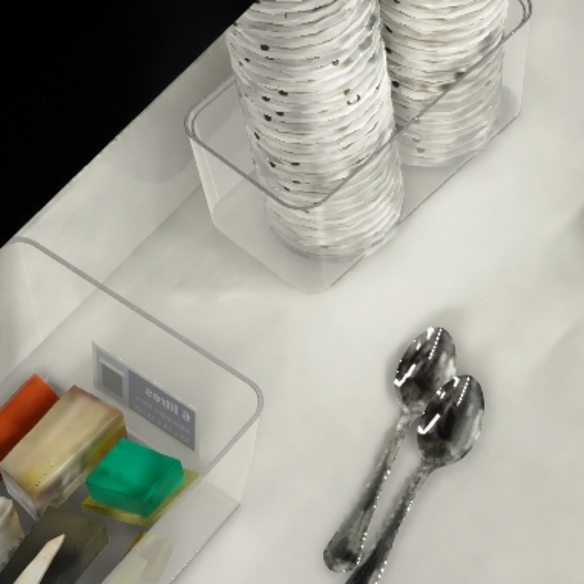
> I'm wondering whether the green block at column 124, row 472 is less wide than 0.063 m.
yep
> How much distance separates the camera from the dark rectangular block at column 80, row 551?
around 1.28 m
